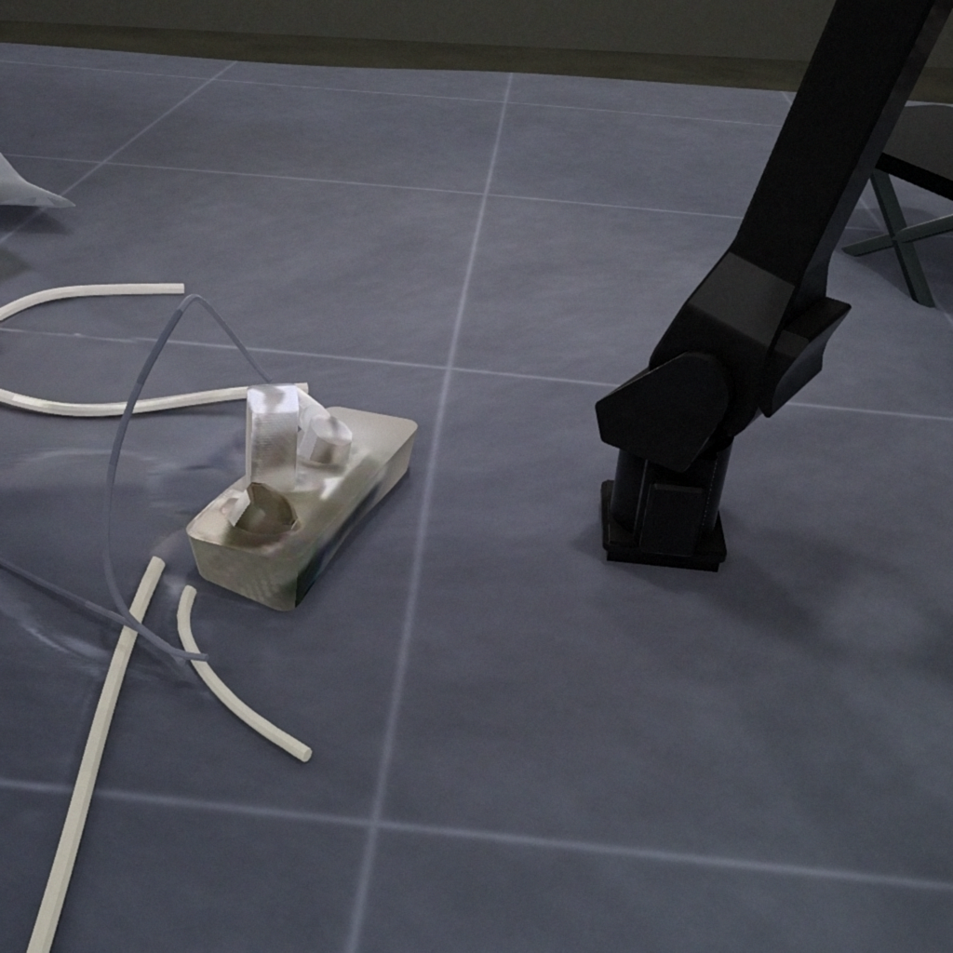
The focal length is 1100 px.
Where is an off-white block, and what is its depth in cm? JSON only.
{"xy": [257, 523], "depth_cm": 52.3}
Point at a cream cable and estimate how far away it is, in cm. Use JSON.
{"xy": [234, 705], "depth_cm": 46.2}
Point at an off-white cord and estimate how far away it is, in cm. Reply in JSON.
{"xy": [123, 288], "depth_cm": 82.6}
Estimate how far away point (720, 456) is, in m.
0.551
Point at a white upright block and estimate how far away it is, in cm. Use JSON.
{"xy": [265, 451], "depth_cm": 54.3}
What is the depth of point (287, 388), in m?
0.554
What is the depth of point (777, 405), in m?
0.501
